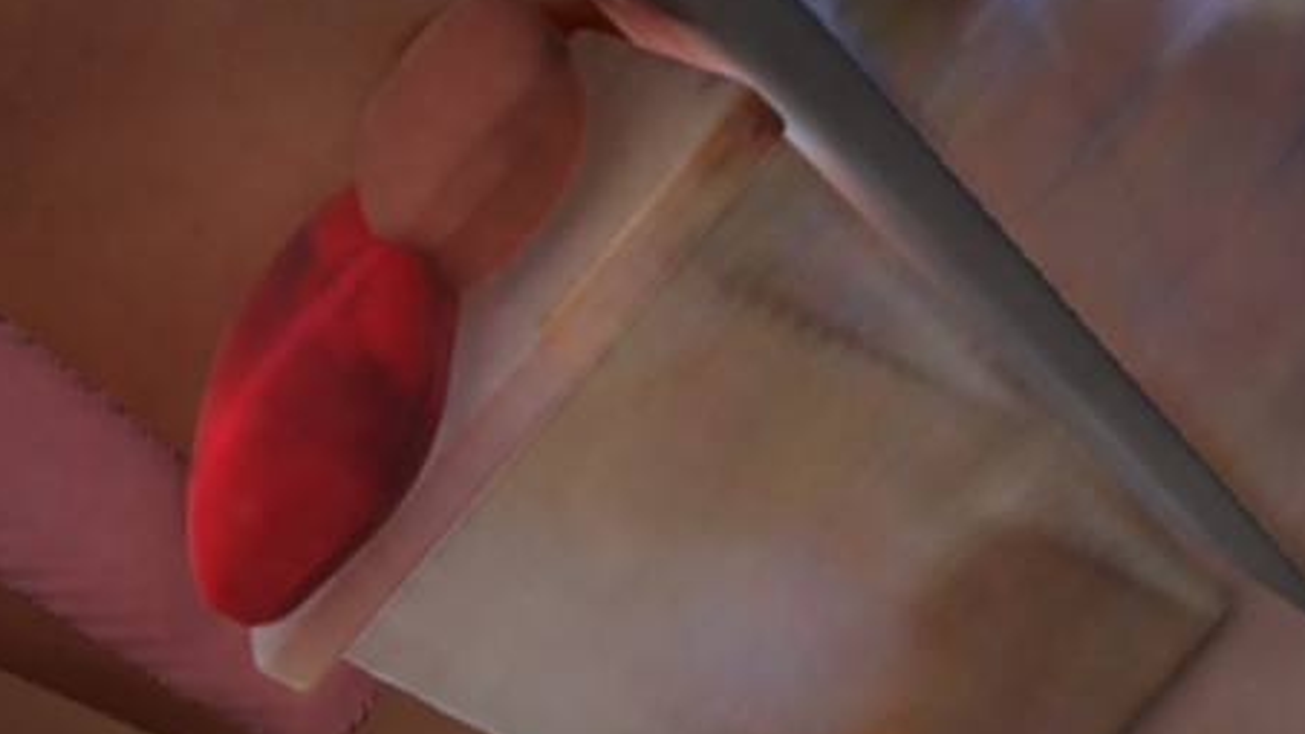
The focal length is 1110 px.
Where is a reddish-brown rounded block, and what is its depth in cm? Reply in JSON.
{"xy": [448, 169], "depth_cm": 43.1}
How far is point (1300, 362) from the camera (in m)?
0.47
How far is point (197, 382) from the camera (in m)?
0.62
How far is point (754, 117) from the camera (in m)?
0.43
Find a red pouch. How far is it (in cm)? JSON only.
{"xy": [371, 380], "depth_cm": 38.5}
